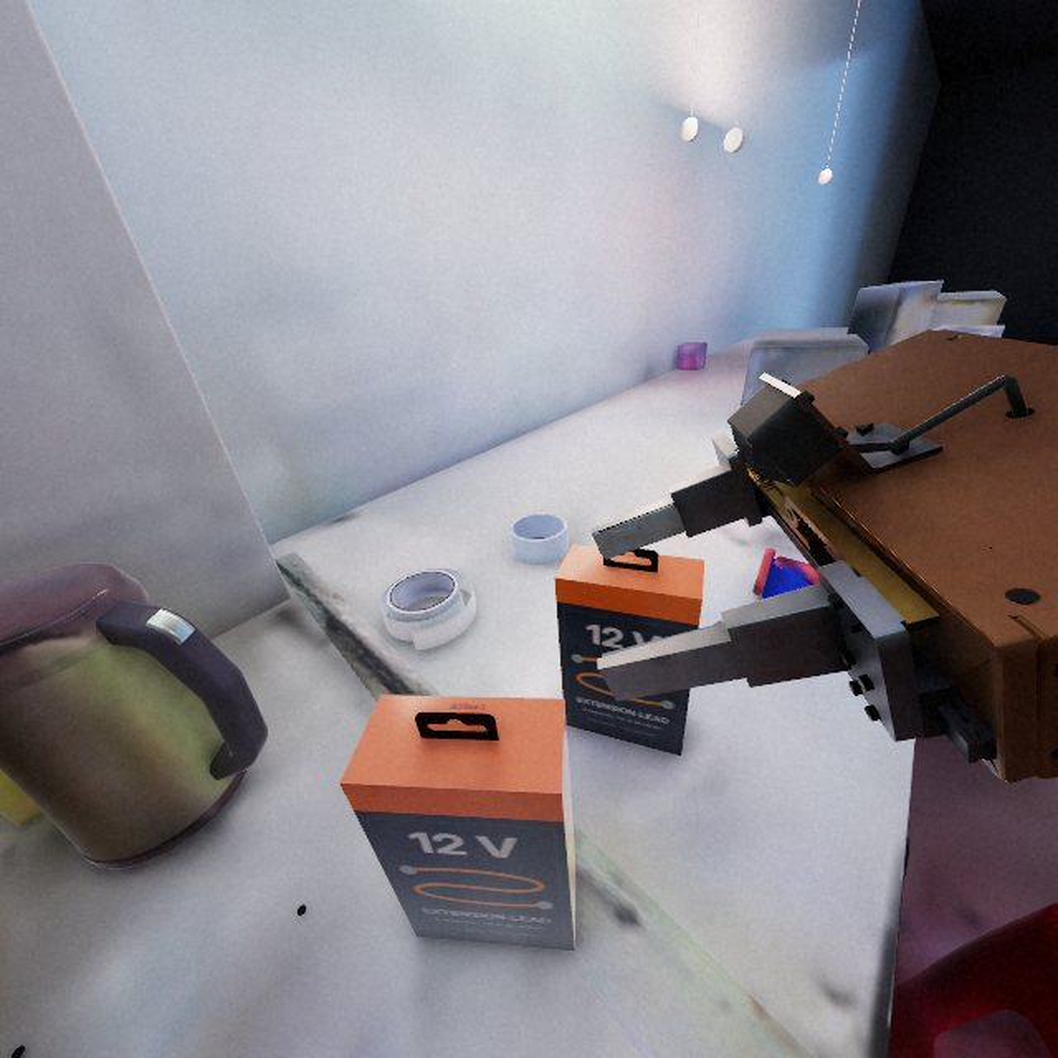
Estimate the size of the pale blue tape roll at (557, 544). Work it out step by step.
Actual size ≈ 8.7 cm
Edges: (510, 542), (566, 536)
Size in the image = √((566 − 510)² + (542 − 536)²) = 56 px
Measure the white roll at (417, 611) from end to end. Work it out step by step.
Actual size ≈ 12.7 cm
Edges: (385, 622), (474, 592)
Size in the image = √((474 − 385)² + (622 − 592)²) = 94 px
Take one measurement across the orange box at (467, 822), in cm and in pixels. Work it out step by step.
Actual size ≈ 11.5 cm
Edges: (359, 822), (573, 822)
Size in the image = 573 − 359 = 214 px
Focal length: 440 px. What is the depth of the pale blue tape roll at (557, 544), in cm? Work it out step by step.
Depth = focal length × actual size / size in the image = 440 × 8.7 / 56 = 68.4 cm
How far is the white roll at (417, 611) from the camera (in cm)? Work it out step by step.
Depth = focal length × actual size / size in the image = 440 × 12.7 / 94 = 59.4 cm
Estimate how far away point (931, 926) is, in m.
0.898
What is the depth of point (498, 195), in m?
1.001
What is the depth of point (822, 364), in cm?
106.6
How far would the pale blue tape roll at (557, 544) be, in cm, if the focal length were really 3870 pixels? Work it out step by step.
Depth = focal length × actual size / size in the image = 3870 × 8.7 / 56 = 601.2 cm
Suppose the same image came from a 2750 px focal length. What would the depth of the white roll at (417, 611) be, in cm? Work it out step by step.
Depth = focal length × actual size / size in the image = 2750 × 12.7 / 94 = 371.5 cm
